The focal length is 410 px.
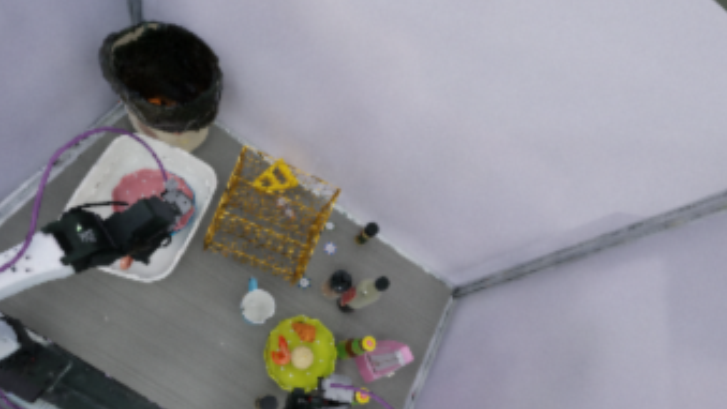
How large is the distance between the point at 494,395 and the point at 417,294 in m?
0.416

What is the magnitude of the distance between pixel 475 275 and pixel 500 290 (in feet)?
0.329

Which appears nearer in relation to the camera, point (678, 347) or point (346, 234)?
point (678, 347)

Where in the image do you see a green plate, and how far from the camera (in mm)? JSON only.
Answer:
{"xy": [290, 371], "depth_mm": 1040}

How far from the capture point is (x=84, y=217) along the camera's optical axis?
1.943ft

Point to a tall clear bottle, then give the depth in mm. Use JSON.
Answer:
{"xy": [374, 292], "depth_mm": 1005}

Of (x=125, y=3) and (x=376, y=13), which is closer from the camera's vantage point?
(x=376, y=13)

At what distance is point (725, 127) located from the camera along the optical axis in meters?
0.675

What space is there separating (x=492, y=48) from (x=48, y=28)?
889 millimetres

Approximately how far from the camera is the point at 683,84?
660 mm

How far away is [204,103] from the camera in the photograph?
1.003 meters

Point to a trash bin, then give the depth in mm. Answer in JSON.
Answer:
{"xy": [161, 58], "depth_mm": 1098}

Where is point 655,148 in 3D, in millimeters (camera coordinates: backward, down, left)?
(-748, -89, -496)

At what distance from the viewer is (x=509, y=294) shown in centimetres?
115.1

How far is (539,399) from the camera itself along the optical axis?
81.0 centimetres

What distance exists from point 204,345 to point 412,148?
71.0cm

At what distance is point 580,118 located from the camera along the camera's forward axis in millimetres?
769

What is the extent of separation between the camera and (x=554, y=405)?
0.769 metres

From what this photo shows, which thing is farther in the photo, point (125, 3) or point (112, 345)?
point (125, 3)

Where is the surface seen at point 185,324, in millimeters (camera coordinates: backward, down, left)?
(-997, 308, 453)
